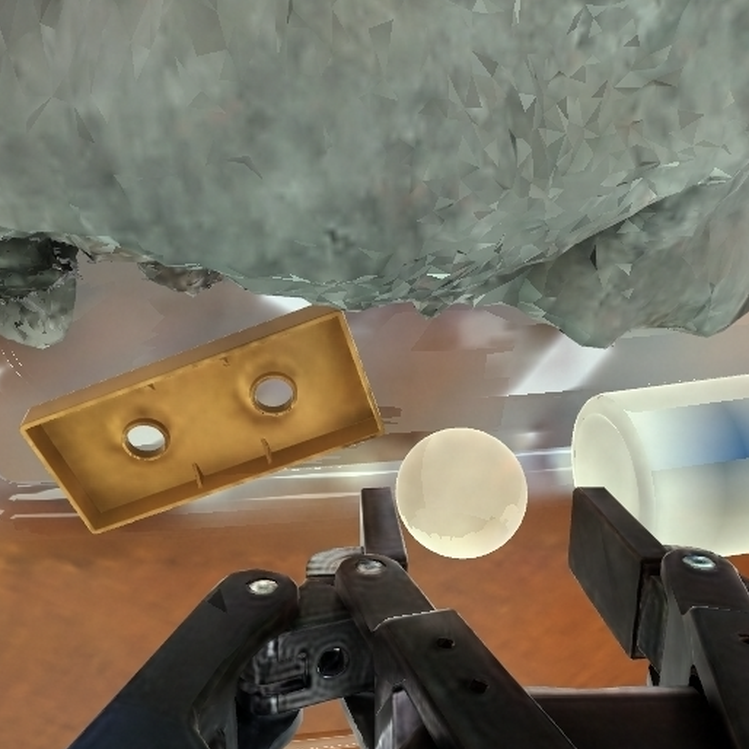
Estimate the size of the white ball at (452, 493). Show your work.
True span ≈ 3.4 cm
Opposite edges: (396, 493), (527, 493)
Span in the image = 527 - 396 = 131 px
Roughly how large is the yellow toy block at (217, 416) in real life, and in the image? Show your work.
True span ≈ 8.8 cm
Opposite edges: (52, 476), (362, 364)
Span in the image = sqrt((362 - 52)^2 + (476 - 364)^2) = 330 px
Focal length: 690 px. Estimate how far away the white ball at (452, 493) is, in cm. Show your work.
Depth = focal length * true span / span in the image = 690 * 3.4 / 131 = 17.9 cm
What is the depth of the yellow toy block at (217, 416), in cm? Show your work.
Depth = focal length * true span / span in the image = 690 * 8.8 / 330 = 18.4 cm
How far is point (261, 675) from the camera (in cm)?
11.3
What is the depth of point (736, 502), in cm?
16.4
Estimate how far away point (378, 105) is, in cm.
10.5
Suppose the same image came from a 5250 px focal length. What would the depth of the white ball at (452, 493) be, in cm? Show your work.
Depth = focal length * true span / span in the image = 5250 * 3.4 / 131 = 136.3 cm
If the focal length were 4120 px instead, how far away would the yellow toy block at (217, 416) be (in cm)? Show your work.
Depth = focal length * true span / span in the image = 4120 * 8.8 / 330 = 109.9 cm
